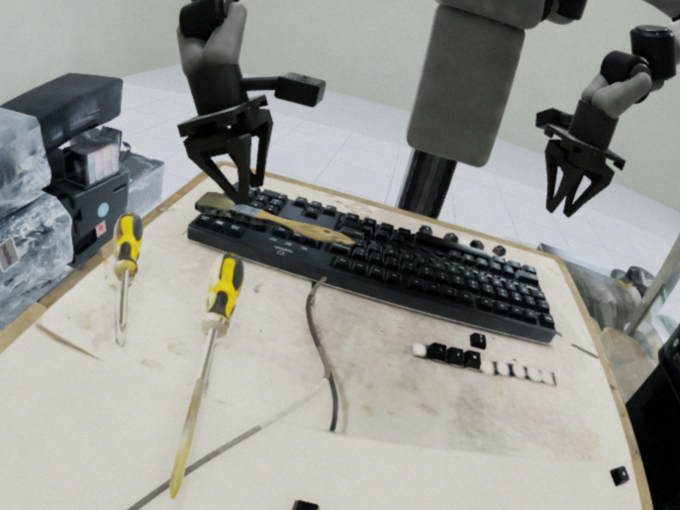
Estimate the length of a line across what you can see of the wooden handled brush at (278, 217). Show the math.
True span ≈ 17.2 cm
Endpoints: (199, 199), (343, 233)
Span in pixels = √((343 − 199)² + (233 − 199)²) = 148 px
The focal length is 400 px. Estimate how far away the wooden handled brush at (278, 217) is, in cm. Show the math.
Depth = focal length × true span / span in pixels = 400 × 17.2 / 148 = 46.5 cm
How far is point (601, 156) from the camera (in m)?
0.359
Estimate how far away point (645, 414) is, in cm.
47.6
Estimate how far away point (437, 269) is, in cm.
42.9
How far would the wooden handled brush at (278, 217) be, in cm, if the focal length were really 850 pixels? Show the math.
Depth = focal length × true span / span in pixels = 850 × 17.2 / 148 = 98.8 cm
